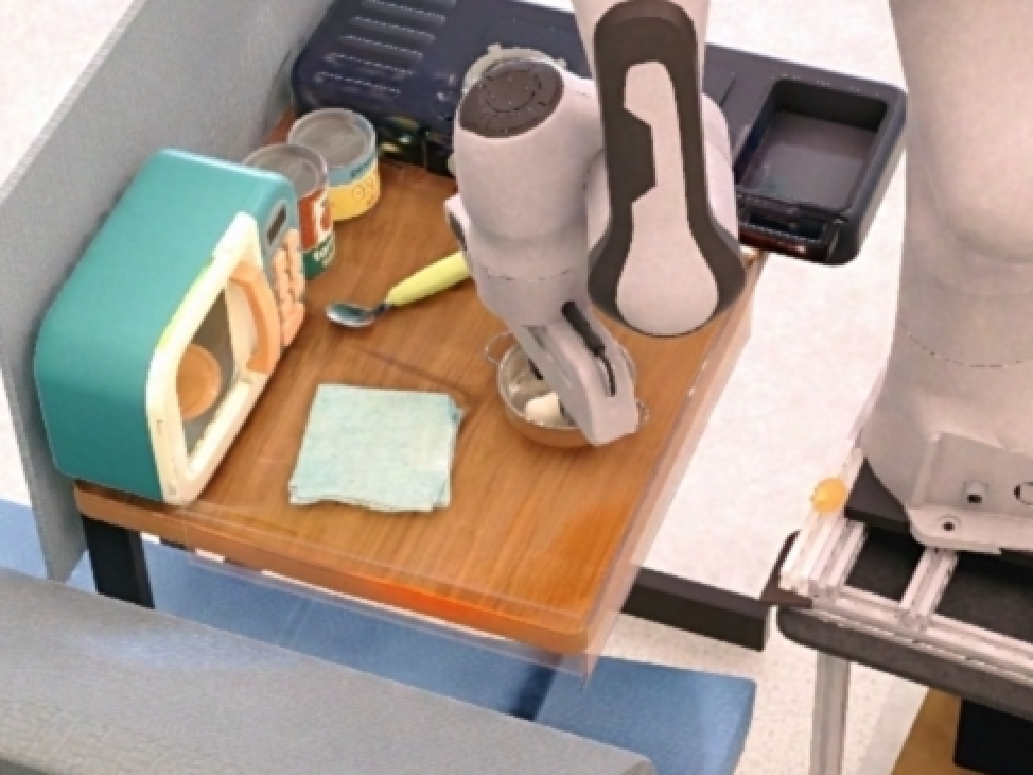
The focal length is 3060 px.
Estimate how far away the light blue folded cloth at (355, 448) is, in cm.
218.0
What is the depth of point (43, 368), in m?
2.068
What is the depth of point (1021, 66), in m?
1.782
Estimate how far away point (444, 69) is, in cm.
238.6
